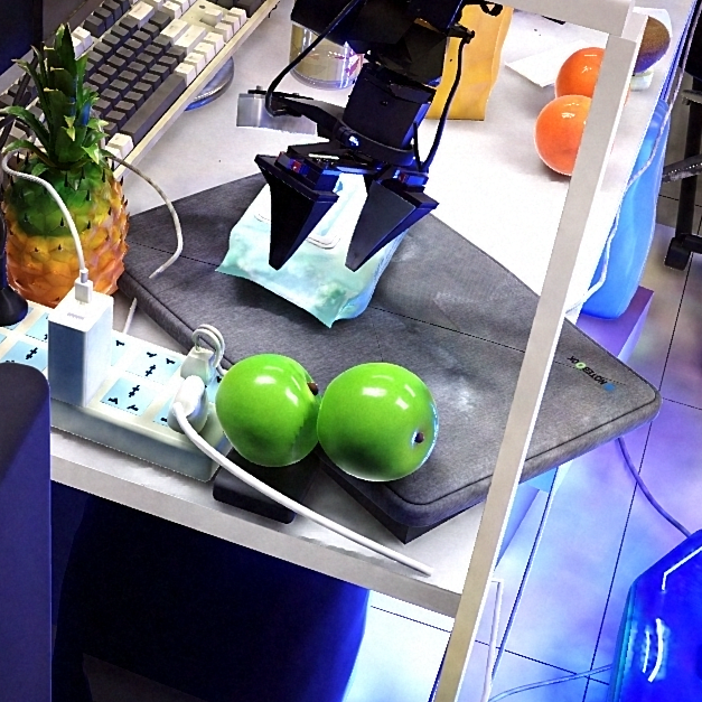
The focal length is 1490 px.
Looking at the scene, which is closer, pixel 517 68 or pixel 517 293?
pixel 517 293

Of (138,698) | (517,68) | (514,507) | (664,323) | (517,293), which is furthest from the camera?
(664,323)

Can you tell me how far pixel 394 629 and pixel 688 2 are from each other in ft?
2.843

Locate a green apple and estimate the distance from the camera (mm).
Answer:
[265, 415], 993 mm

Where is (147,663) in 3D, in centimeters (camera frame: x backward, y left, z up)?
(-127.9, 17.5, -26.8)

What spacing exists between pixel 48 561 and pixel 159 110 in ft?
1.804

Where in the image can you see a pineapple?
(83,168)

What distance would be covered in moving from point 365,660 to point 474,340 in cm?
83.1

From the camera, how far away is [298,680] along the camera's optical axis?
131.4cm

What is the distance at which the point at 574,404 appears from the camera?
1125 mm

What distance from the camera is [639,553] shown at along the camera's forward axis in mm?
2109

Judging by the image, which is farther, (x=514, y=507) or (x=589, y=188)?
(x=514, y=507)

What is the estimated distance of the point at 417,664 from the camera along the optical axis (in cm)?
190.3

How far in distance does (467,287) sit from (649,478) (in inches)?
42.85

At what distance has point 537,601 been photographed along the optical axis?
201.3cm

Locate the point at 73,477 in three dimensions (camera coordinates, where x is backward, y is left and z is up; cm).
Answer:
(-105.9, 19.7, -9.0)

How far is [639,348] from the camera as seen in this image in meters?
2.481

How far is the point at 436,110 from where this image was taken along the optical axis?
147.5 centimetres

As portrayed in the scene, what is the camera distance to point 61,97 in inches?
41.73
